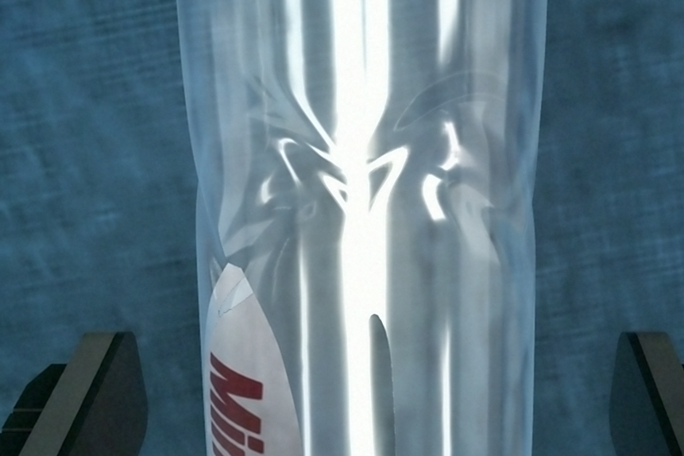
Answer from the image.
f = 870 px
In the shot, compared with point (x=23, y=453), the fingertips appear higher.
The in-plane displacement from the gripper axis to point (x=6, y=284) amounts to 84 millimeters to the left and 14 millimeters down.
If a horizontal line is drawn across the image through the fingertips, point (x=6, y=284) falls above it.
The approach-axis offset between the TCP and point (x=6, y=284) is 43 millimeters.
